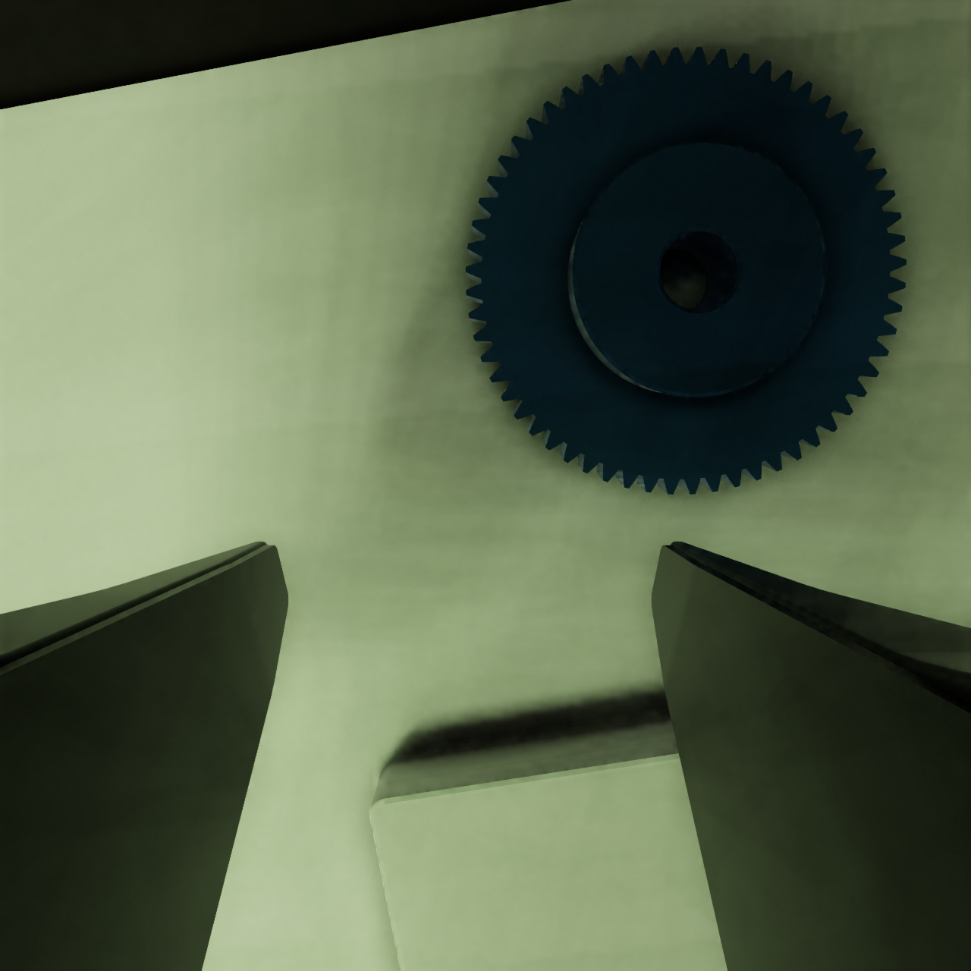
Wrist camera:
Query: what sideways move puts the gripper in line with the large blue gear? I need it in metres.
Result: 0.019 right
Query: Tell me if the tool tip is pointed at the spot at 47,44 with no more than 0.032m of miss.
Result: no
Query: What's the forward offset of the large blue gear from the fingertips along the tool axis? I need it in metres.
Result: 0.034
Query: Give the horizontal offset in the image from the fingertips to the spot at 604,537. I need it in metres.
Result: 0.021 right
